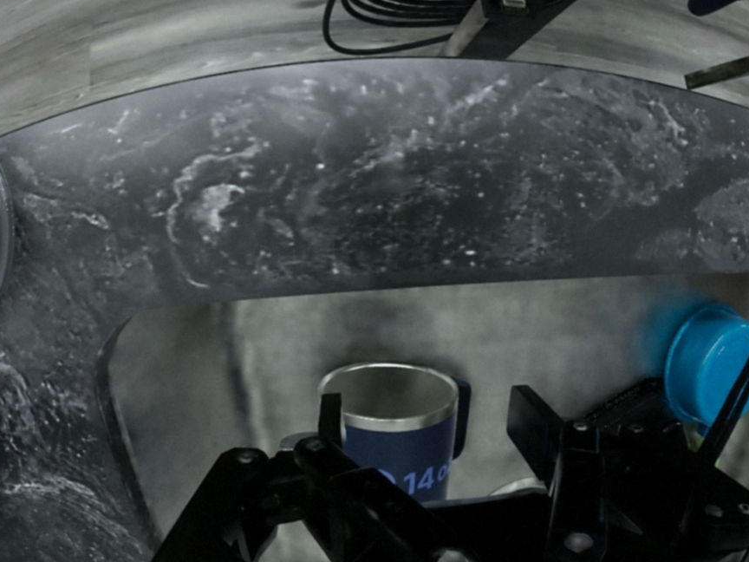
How far sideways, vertically and forward or back is the point at (275, 447) from the tool tip?
Answer: 8.9 centimetres to the left; 10.5 centimetres down; 14.6 centimetres forward.
Give the horizontal offset in the image from the fingertips to the point at (120, 393).
Answer: 14.3 centimetres to the left.
Where does the point at (484, 425) sit laterally compared with the fingertips?
Answer: 8.1 centimetres to the right.
Should the arm shift up or down, in the image from its camera, to be aimed at the point at (484, 425)?
Answer: Down.
How much further along its pointing direction must the tool tip go to reach the level of the point at (120, 393)?
Answer: 2.2 centimetres.
What forward advance puts the fingertips level with the point at (484, 425)?
Answer: 14.7 centimetres.
